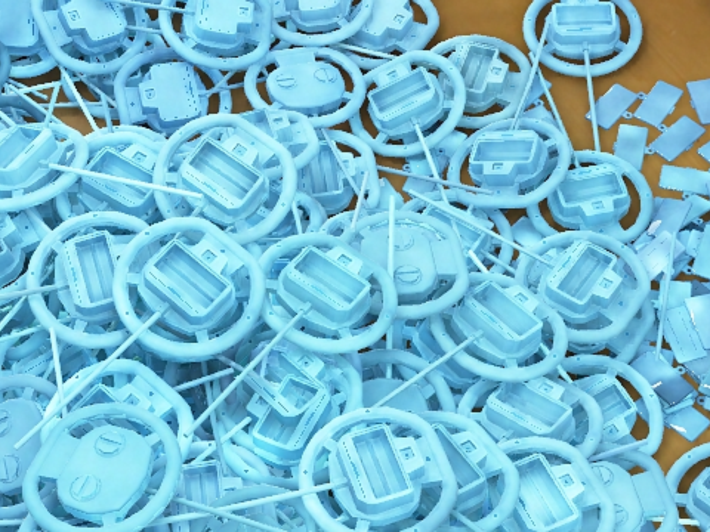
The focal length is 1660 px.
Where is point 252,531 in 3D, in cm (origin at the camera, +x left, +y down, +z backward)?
(6.6, 17.2, -106.9)

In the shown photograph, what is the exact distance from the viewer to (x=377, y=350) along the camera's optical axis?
1191 millimetres

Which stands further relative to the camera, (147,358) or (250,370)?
(147,358)

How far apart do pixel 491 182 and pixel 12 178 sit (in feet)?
1.305

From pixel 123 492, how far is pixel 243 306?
198 mm

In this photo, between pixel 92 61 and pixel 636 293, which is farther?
pixel 92 61

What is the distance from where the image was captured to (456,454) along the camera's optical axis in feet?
3.647

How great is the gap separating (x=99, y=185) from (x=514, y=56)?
432 millimetres

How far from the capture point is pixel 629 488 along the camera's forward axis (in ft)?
3.780

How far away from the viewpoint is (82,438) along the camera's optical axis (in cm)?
108.6

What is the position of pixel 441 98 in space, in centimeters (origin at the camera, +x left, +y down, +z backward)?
(-7.4, -14.3, -141.4)

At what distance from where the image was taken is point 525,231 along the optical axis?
136.8 cm

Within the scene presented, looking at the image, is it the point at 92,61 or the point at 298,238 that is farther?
the point at 92,61

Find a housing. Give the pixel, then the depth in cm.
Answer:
(237,160), 120.1 cm

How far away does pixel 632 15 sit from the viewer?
4.875 ft

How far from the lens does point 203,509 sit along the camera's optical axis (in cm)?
105.7

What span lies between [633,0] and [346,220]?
384 millimetres

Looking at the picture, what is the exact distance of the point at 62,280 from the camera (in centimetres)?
116.5
